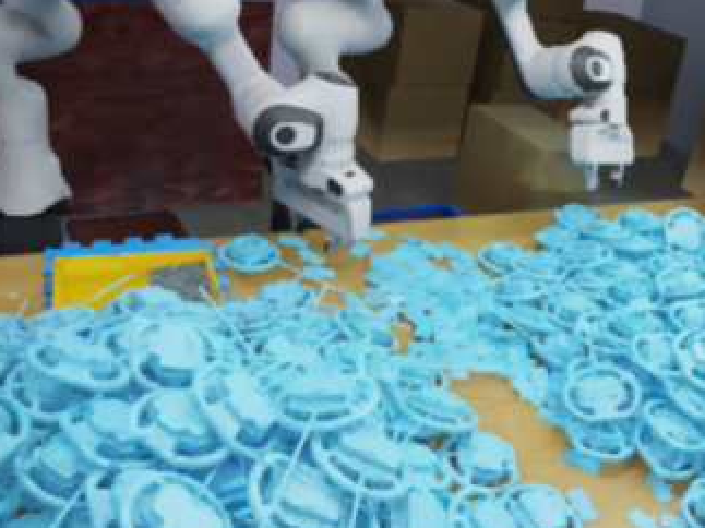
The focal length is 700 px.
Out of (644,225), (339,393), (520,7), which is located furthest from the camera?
(644,225)

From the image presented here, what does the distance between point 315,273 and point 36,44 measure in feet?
2.043

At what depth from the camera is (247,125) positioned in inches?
41.07

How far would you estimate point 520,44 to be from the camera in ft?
4.082

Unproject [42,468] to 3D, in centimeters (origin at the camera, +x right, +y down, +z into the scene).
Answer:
(-27.7, 18.8, 57.4)

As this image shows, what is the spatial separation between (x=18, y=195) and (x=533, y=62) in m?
0.988

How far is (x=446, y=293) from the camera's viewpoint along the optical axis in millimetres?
1139

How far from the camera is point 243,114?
1.066 meters

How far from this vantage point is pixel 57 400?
2.081ft

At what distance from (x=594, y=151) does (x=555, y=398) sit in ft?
1.624

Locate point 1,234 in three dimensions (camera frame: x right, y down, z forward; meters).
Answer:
(-0.654, -0.052, 1.194)

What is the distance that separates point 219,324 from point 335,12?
69.1 cm

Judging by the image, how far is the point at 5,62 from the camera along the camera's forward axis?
104.4 centimetres

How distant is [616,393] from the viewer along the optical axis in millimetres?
887

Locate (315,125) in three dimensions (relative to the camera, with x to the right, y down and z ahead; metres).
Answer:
(-0.054, -0.207, 1.035)

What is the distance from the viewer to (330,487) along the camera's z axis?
0.621m

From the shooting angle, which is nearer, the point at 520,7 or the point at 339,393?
the point at 339,393

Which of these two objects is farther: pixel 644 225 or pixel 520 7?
pixel 644 225

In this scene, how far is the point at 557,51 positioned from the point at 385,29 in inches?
13.61

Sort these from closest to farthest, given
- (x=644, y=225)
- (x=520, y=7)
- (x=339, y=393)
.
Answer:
(x=339, y=393), (x=520, y=7), (x=644, y=225)

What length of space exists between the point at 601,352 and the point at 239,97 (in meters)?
0.688

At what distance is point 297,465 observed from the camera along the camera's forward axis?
0.632 metres
